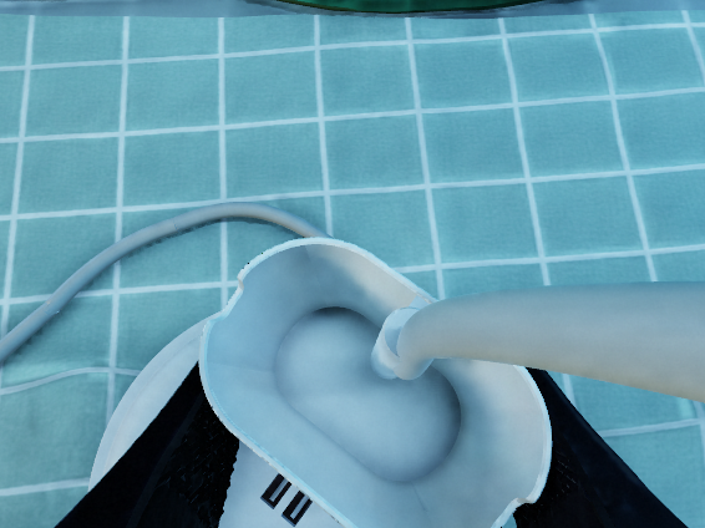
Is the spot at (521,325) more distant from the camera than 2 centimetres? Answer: Yes
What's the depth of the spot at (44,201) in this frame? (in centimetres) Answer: 18.0 centimetres
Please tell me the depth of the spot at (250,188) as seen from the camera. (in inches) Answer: 7.1 inches
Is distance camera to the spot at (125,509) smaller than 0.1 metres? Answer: Yes
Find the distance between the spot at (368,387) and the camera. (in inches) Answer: 4.7 inches
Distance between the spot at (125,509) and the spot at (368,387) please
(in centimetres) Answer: 7.6 centimetres
